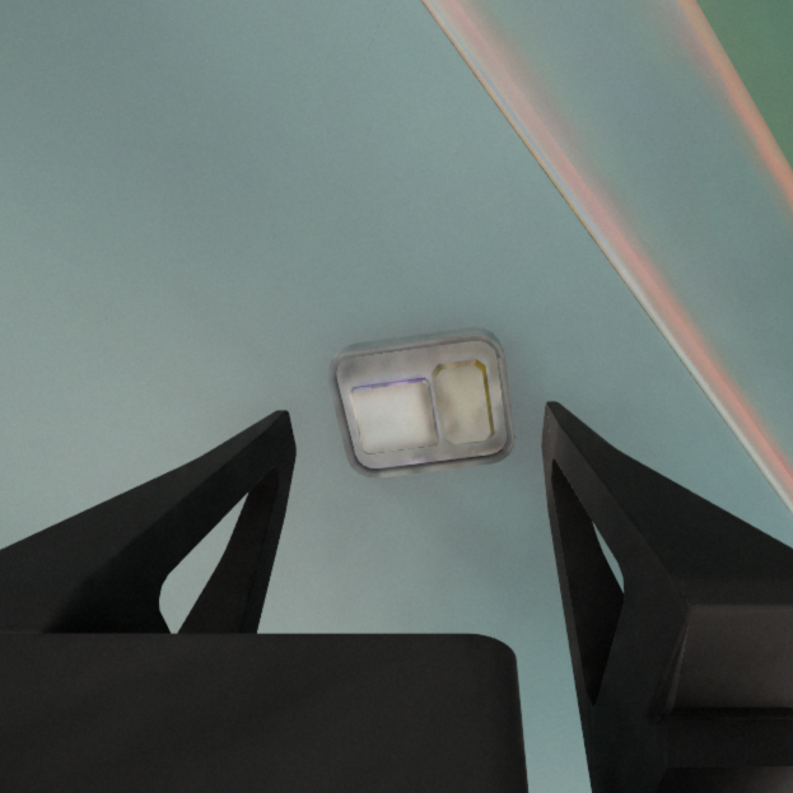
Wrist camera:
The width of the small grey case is 4 centimetres.
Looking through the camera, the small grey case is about 14 centimetres away.
